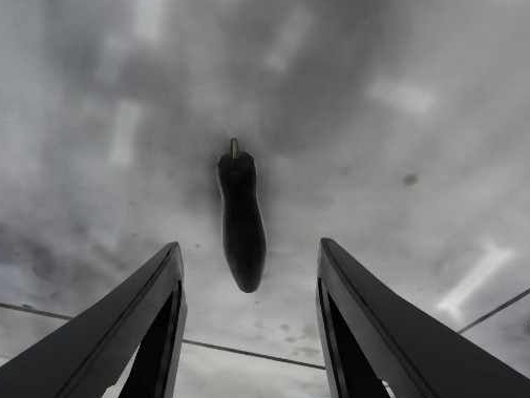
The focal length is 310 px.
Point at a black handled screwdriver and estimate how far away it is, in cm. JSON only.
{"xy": [238, 228], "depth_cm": 14.2}
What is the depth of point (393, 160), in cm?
14.2
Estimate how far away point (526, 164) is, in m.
0.143
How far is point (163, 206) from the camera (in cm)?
16.1
